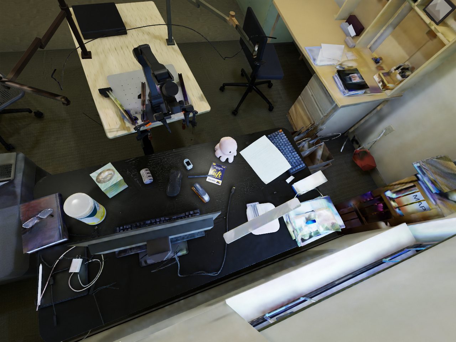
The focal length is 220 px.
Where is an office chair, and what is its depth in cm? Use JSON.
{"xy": [268, 67], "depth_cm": 211.5}
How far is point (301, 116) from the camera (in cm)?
232.4
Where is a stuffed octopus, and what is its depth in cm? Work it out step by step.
Location: (230, 150)
Edges: (220, 159), (234, 140)
Size in pixels = √((234 − 220)² + (159 − 140)²) = 24 px
Physical size ≈ 15.0 cm
Distance = focal length × physical size / size in pixels = 220 × 15.0 / 24 = 137.5 cm
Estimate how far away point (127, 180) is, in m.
1.234
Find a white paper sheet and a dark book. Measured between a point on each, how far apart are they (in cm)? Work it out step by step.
White paper sheet: at (269, 163), depth ≈ 142.3 cm
Dark book: at (42, 236), depth ≈ 101.0 cm
Offset across the image ≈ 119.6 cm
Depth offset = 142.3 − 101.0 = 41.3 cm
Straight-line distance = √(offset across the image² + depth offset²) = √(119.6² + 41.3²) = 126.5 cm
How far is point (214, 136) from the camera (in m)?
2.307
